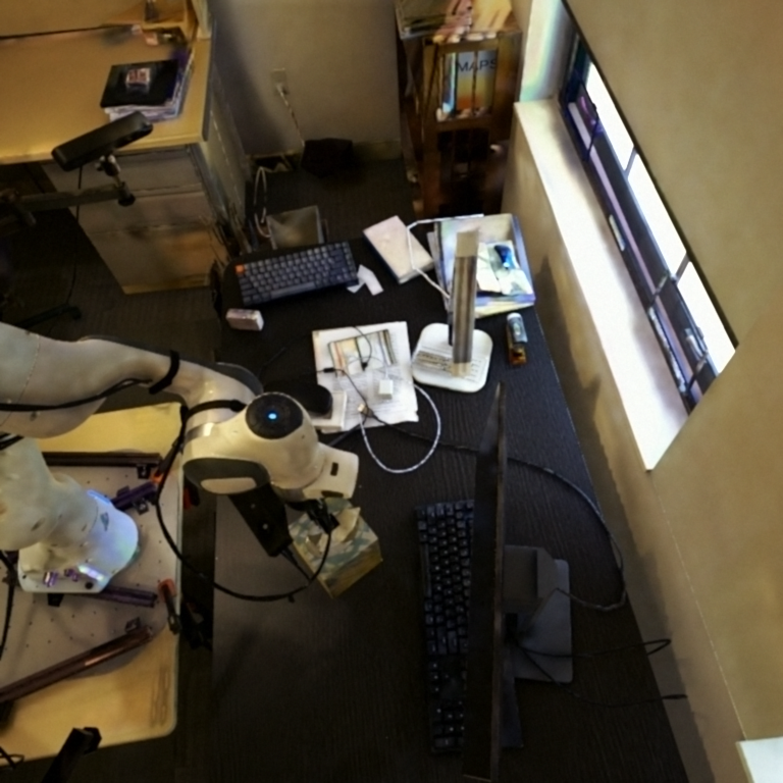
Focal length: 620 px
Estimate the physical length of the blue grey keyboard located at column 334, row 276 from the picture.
30 cm.
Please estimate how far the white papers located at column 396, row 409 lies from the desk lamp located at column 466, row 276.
37 cm.
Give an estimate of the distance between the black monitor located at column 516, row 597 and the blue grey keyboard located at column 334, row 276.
97 cm.
